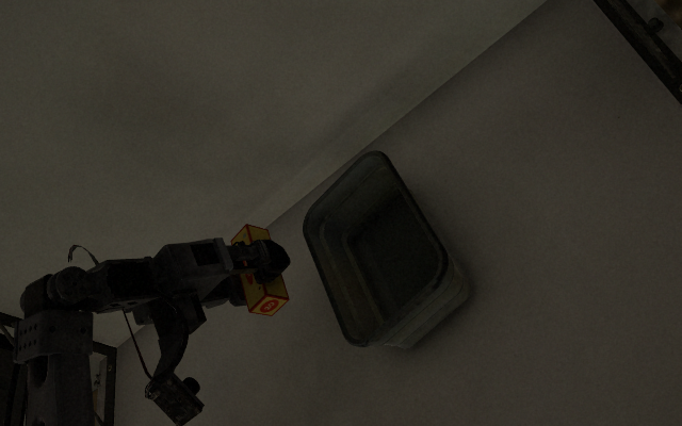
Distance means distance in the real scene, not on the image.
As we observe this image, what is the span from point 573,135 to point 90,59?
41.6 cm

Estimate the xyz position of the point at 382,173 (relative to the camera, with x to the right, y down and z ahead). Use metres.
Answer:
(0.039, -0.038, 0.625)

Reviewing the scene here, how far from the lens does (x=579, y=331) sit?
1.536 feet

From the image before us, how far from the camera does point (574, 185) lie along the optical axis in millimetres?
519

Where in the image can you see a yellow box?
(277, 297)

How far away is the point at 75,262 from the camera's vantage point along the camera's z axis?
76.9 centimetres

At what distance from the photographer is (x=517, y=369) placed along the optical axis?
489 millimetres

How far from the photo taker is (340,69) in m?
0.637

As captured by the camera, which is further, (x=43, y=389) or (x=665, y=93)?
(x=665, y=93)

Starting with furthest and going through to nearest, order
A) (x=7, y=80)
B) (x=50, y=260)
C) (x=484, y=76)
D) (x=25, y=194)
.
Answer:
(x=50, y=260) → (x=25, y=194) → (x=484, y=76) → (x=7, y=80)

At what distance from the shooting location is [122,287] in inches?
18.33

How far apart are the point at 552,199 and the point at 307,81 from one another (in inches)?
10.12

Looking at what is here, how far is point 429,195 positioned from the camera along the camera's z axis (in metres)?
0.622

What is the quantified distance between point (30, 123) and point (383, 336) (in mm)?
382

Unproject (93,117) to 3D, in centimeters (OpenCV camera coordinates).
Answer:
(-23.3, -9.0, 62.6)

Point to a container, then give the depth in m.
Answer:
[356, 249], 0.657 m

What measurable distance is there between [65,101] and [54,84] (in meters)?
0.020

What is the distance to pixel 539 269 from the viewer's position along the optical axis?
510 mm

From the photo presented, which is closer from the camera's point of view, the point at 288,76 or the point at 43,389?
the point at 43,389
